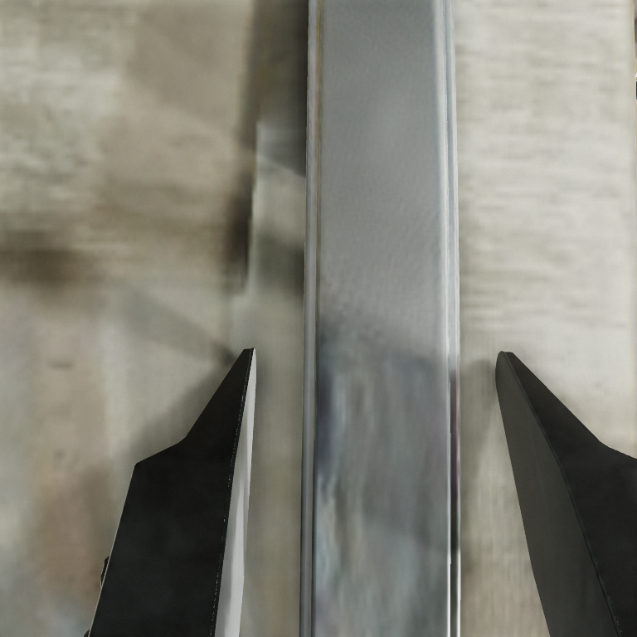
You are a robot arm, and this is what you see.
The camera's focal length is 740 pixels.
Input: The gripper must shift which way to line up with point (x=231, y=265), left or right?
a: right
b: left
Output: b
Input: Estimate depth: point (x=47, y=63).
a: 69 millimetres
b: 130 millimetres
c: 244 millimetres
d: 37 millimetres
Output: b
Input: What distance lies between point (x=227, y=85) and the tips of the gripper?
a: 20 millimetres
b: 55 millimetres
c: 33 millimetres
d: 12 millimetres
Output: b
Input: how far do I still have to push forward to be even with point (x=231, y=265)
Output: 11 millimetres
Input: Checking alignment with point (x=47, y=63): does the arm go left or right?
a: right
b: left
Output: b
